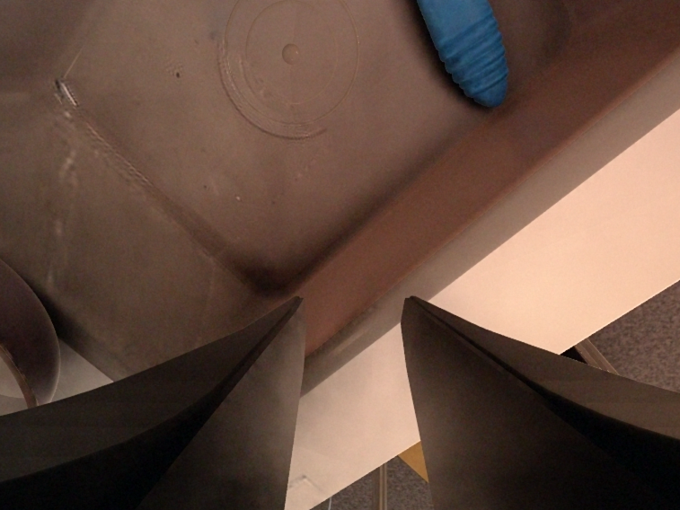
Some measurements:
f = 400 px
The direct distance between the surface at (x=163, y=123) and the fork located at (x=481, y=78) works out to 0.14 meters.
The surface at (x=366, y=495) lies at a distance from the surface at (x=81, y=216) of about 1.11 meters.
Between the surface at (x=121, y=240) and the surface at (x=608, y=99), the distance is 0.18 meters.
